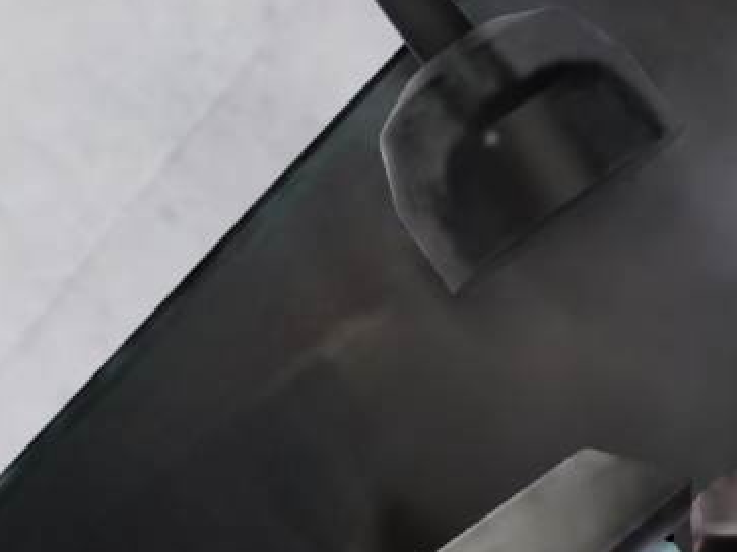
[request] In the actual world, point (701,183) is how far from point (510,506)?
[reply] Around 10.5 cm
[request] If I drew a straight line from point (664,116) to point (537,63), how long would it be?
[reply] Around 1.6 cm
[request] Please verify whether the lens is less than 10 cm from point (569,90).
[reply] No
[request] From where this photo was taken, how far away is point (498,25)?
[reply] Around 19.5 cm
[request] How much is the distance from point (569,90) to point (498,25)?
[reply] Around 1.2 cm
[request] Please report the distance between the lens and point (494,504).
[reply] Around 21.8 cm
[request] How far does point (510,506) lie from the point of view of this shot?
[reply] Around 12.0 cm
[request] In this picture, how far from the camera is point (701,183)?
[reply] Around 21.7 cm
